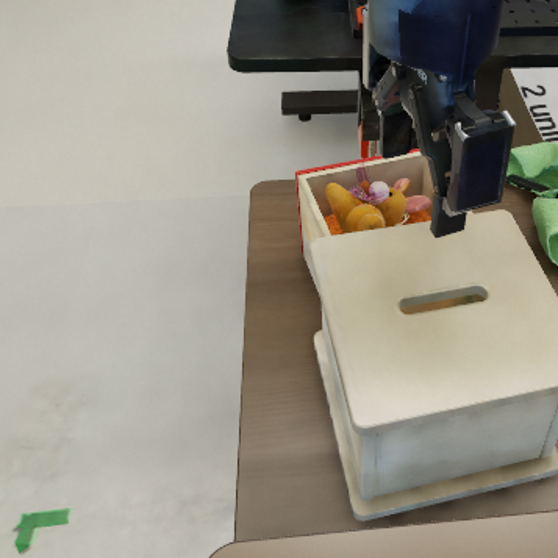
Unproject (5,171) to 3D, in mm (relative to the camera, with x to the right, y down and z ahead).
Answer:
(-642, -265, 1862)

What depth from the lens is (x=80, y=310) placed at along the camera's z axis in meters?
1.558

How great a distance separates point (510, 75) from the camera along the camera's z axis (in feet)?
5.570

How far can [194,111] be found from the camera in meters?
1.973

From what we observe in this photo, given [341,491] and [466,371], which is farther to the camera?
[341,491]

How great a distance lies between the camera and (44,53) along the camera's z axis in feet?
7.233

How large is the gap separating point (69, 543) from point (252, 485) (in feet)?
2.739

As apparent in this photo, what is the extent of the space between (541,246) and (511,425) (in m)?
0.233

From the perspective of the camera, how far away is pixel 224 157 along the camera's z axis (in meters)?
1.841

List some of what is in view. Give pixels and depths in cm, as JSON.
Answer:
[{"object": "orange stuffed animal", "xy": [375, 208], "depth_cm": 56.1}]

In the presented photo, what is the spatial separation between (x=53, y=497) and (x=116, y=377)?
230 mm

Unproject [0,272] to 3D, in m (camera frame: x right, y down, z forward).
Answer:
(-0.566, -0.021, 1.643)

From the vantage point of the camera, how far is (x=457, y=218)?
44.7 cm

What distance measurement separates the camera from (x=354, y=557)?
0.351 meters

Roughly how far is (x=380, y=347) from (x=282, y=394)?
138mm

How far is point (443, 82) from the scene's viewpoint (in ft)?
1.242
